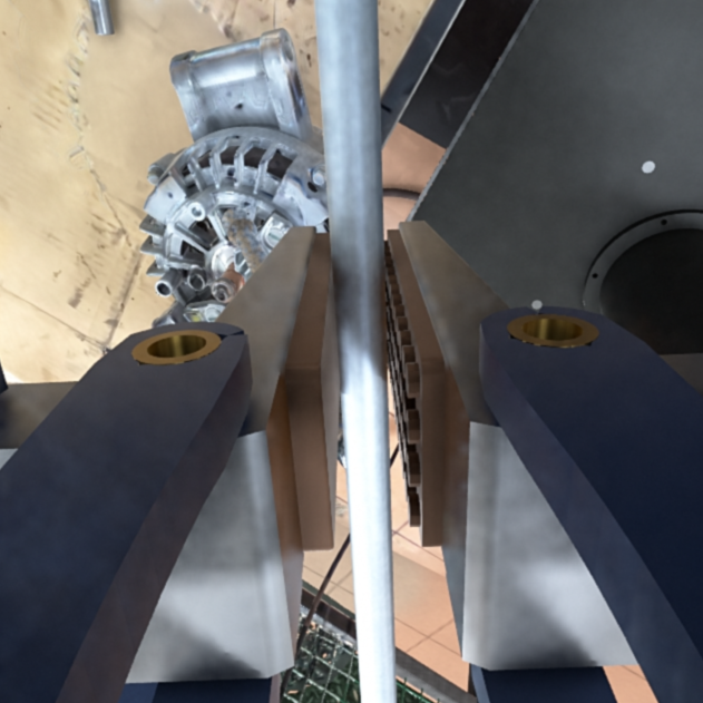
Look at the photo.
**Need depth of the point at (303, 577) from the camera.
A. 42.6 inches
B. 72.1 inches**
B.

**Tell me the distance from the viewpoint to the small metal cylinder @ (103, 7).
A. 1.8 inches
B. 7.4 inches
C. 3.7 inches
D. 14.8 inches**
D.

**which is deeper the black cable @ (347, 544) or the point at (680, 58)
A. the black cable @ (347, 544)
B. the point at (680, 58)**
A.

